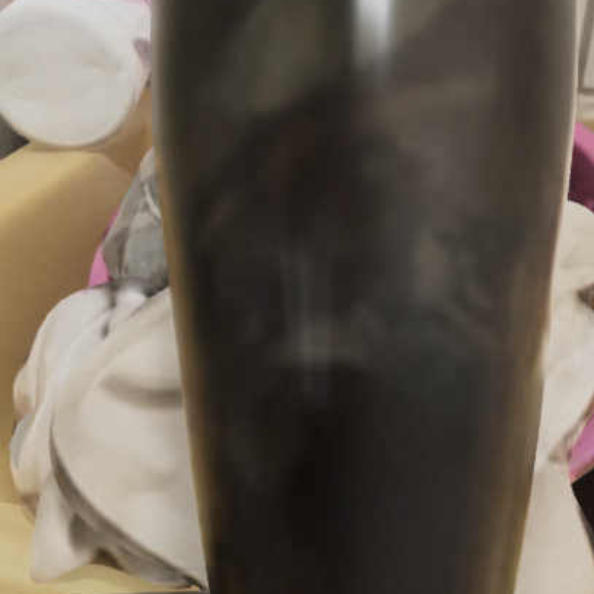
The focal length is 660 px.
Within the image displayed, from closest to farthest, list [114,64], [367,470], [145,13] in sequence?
[367,470] → [114,64] → [145,13]

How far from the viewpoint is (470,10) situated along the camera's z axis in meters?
0.101

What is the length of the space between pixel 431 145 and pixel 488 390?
0.038 m

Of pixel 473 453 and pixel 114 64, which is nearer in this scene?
pixel 473 453

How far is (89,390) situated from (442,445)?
0.456 ft

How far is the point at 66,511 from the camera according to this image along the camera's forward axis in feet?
0.742

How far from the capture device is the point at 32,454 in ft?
0.824

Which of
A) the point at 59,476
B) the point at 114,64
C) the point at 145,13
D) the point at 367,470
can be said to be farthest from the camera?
the point at 145,13

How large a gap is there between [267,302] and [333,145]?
0.025 metres

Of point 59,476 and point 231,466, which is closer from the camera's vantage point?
point 231,466

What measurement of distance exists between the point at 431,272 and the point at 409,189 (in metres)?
0.013

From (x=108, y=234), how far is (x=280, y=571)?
0.259 m

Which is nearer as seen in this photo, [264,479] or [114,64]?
[264,479]

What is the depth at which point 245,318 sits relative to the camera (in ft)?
0.330

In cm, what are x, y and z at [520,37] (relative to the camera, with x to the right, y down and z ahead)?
(3.7, -4.2, 10.5)

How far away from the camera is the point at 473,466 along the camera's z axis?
0.321ft

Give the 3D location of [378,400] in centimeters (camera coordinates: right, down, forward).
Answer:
(1.2, 1.5, 9.5)

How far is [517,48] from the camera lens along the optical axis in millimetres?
104

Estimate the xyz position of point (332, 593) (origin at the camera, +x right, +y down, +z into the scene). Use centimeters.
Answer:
(0.5, 4.1, 9.5)

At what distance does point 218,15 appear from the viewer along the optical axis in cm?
10.8

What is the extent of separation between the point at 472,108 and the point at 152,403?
145 mm

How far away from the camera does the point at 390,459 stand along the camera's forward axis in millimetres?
95

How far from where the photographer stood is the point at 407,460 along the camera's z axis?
95mm
